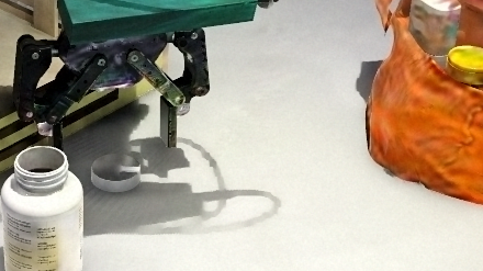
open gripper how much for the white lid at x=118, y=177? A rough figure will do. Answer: Approximately 4 cm.
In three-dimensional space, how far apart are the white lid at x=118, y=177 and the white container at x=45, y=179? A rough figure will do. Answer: Approximately 15 cm.
